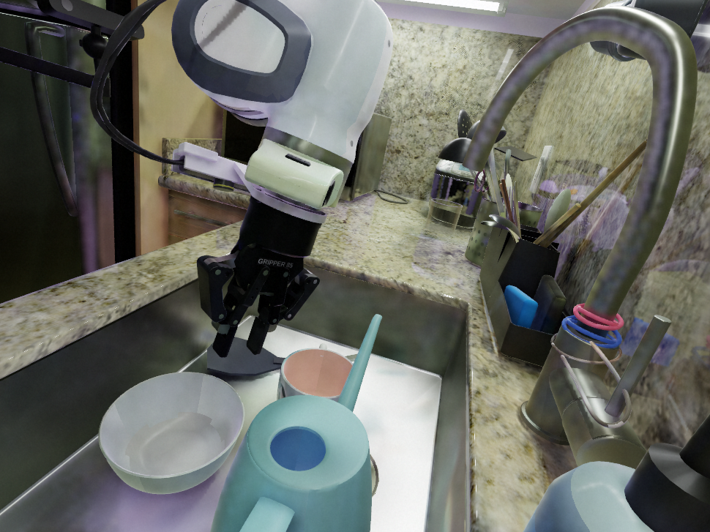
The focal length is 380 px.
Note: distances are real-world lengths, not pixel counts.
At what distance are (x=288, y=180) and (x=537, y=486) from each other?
0.302m

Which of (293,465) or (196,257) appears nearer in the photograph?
(293,465)

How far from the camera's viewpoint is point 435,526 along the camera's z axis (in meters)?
0.371

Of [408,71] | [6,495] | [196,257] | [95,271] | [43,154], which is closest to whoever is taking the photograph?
[6,495]

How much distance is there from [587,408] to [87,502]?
1.482ft

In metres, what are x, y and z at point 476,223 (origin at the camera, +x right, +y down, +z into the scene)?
(0.256, -0.090, 0.812)

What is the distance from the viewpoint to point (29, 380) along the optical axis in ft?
1.104

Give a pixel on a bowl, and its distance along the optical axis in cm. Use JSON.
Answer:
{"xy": [165, 444], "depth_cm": 43.9}

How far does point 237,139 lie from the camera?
1209 millimetres

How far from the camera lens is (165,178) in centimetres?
105.6

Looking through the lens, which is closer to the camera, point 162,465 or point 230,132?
point 162,465

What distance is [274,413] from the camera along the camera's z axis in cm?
29.7

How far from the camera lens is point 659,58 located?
0.910ft

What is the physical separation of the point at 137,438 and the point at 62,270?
791mm

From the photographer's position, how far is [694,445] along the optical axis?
0.400ft

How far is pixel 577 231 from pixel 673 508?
535 mm

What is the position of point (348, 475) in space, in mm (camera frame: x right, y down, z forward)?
(-5, 141, 257)

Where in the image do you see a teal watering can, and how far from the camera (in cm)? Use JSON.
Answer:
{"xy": [272, 479], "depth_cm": 24.5}

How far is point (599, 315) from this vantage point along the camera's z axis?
31.6 centimetres
